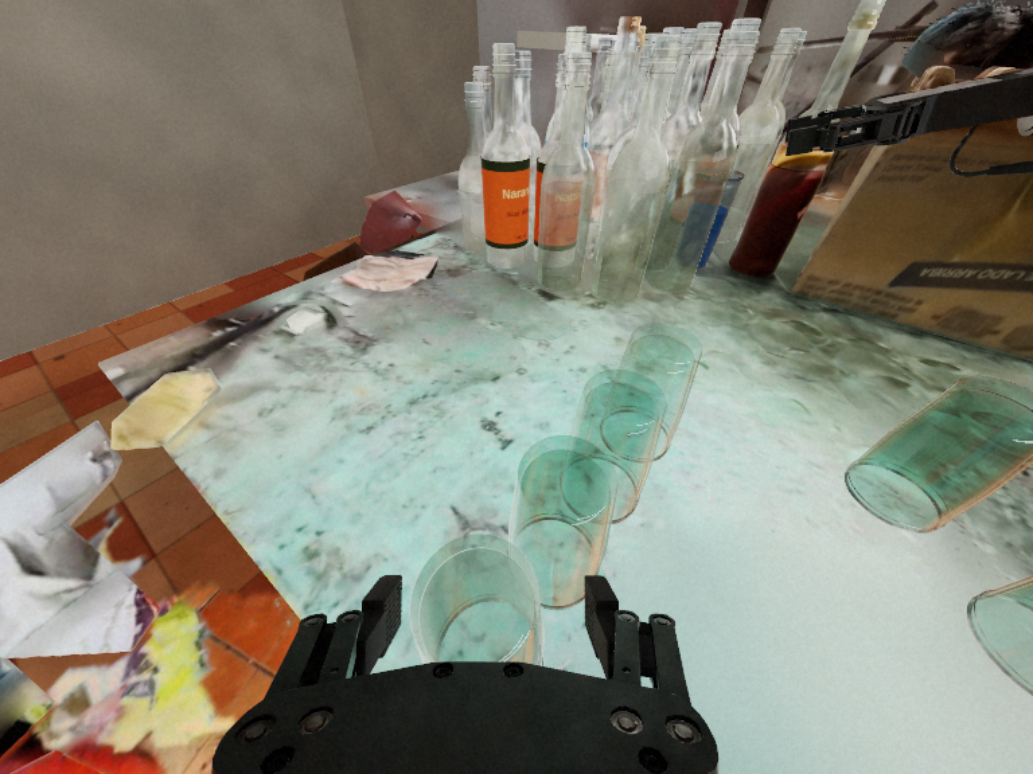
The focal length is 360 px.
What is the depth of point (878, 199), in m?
0.437
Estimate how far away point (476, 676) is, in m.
0.081
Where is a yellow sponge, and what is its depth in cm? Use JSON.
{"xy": [199, 386], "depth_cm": 36.2}
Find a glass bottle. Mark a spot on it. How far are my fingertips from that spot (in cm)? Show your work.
Where the fingertips would meet: at (492, 602), depth ≈ 13.5 cm
Glass bottle: at (697, 199), depth ≈ 46.0 cm
Ahead = object depth - fingertip depth = 46.0 - 13.5 = 32.5 cm
Right of the fingertips ≈ 23.7 cm
Down from the fingertips ≈ -31.7 cm
Distance = √(ahead² + right² + down²) = √(32.5² + 23.7² + (-31.7)²) = 51.2 cm
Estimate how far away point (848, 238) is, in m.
0.475
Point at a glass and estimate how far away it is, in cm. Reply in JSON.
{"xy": [961, 462], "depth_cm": 23.6}
